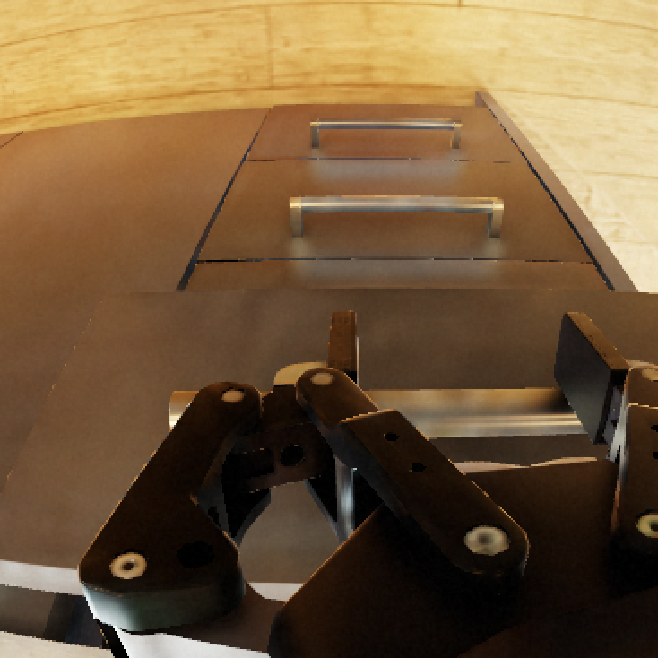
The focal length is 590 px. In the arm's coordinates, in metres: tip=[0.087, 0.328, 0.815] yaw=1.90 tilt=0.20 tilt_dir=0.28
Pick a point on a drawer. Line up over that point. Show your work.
Drawer: pixel (476, 199)
Spot straight below the gripper: (377, 19)
Gap right in the image: about 0.063 m
Gap up in the image: about -0.084 m
Image right, in the arm's axes = (cos(yaw), sin(yaw)) = (cos(1.90), sin(1.90)) = (-0.323, 0.946)
Image up, in the arm's axes = (-sin(yaw), cos(yaw)) = (-0.946, -0.323)
Move = gap right * image right + gap up * image up = 0.063 * (-0.323, 0.946) + (-0.084) * (-0.946, -0.323) = (0.059, 0.087) m
New position = tip + move = (0.087, 0.328) + (0.059, 0.087) = (0.146, 0.415) m
Distance to move = sqrt(0.059^2 + 0.087^2) = 0.105 m
Lined up before the move (within 0.02 m)? 0.105 >= 0.02, so no
